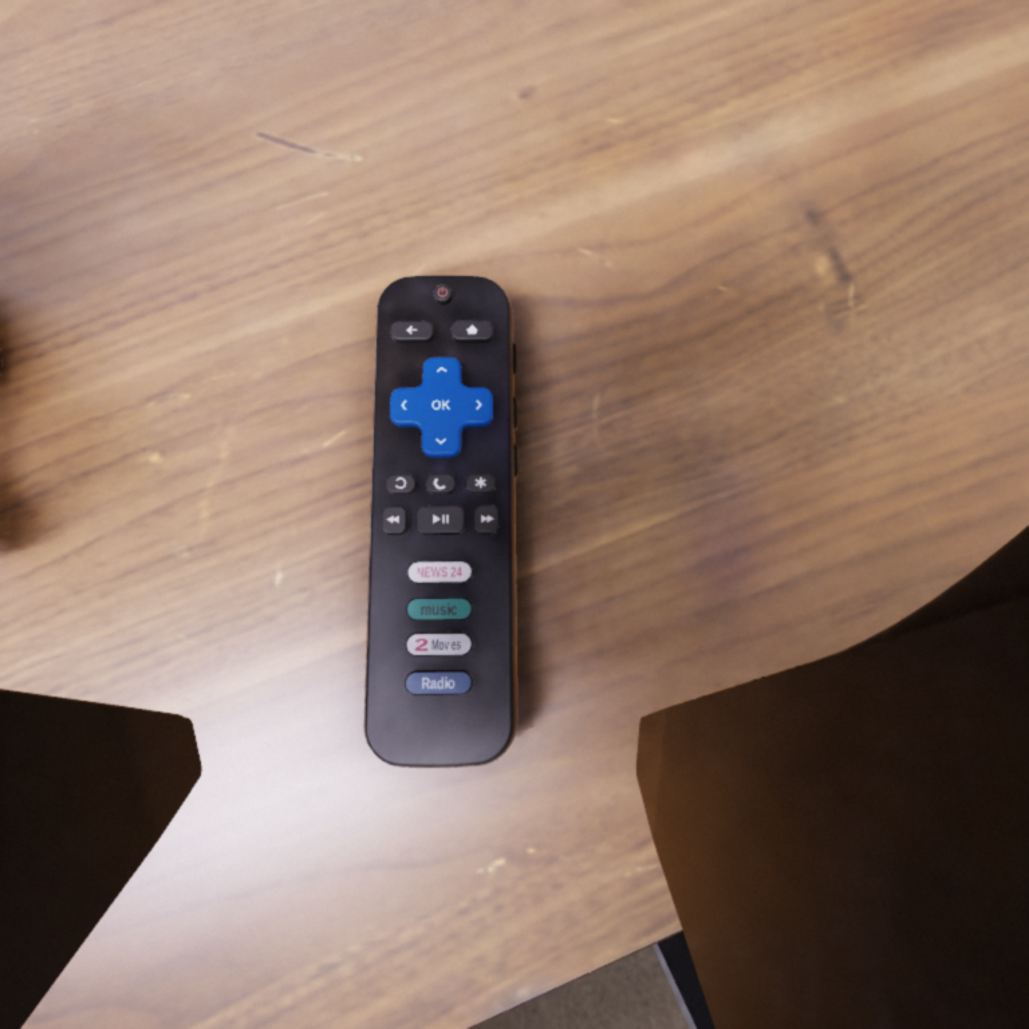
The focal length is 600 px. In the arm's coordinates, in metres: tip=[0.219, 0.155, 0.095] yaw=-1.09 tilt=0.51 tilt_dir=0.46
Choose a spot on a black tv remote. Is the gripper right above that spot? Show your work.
Black tv remote: at (456, 414)
Where the gripper would land: (449, 696)
Gap right in the picture ≈ 0.000 m
Gap up in the picture ≈ 0.077 m
Picture right, in the arm's axes = (cos(yaw), sin(yaw)) = (cos(-1.09), sin(-1.09)) = (0.462, -0.887)
Picture up, in the arm's axes = (-sin(yaw), cos(yaw)) = (0.887, 0.462)
Move = gap right × picture right + gap up × picture up = 0.000 × (0.462, -0.887) + 0.077 × (0.887, 0.462) = (0.068, 0.036) m
New position = tip + move = (0.219, 0.155) + (0.068, 0.036) = (0.287, 0.191) m
Length of the move = √(0.068² + 0.036²) = 0.077 m
Lined up (within 0.02 m)? 0.077 ≥ 0.02, so no
